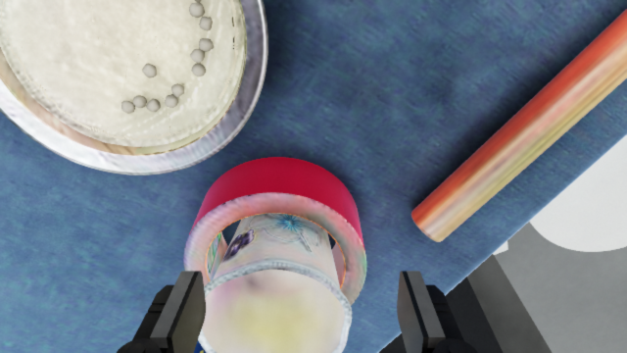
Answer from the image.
the metal bowl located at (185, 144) vs the stick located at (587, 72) gripper proximity	the metal bowl
tool-frame move to pixel (440, 120)	right by 7.7 centimetres / up by 3.8 centimetres / forward by 10.4 centimetres
distance, fingertips to the red tape roll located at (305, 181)	7.9 centimetres
fingertip-to-pixel (262, 209) lateral offset	left by 2.2 centimetres
claw tip to pixel (514, 38) distance	17.0 centimetres
jaw tips to pixel (262, 209) forward along the approach axis	6.1 centimetres
